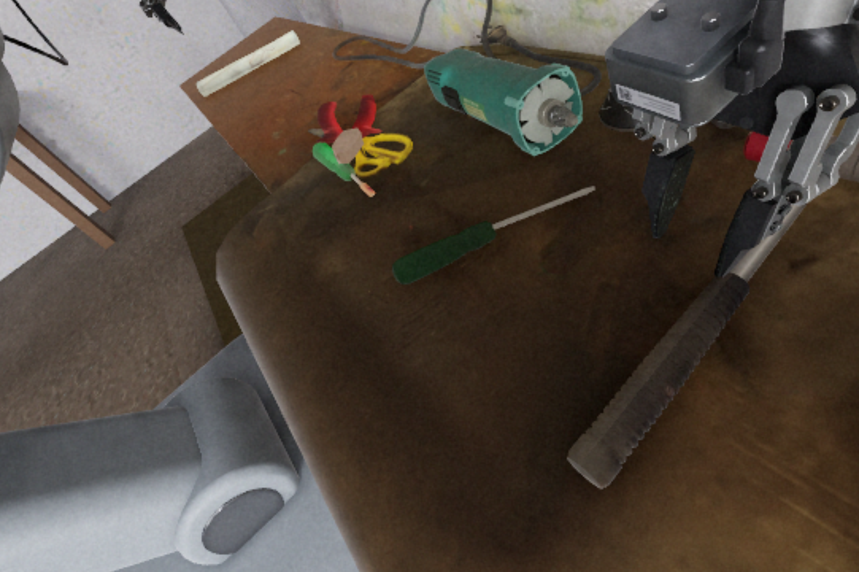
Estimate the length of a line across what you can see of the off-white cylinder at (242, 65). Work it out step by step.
True span ≈ 26.4 cm
Opposite edges: (198, 90), (297, 36)
Apparent span = √((297 - 198)² + (90 - 36)²) = 113 px
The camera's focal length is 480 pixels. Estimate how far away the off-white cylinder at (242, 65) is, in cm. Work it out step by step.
Depth = focal length · true span / apparent span = 480 · 26.4 / 113 = 112.1 cm
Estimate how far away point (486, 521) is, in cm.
28.5
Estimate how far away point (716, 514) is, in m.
0.242
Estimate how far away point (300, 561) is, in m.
0.559
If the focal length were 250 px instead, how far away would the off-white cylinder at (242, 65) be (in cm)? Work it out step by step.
Depth = focal length · true span / apparent span = 250 · 26.4 / 113 = 58.4 cm
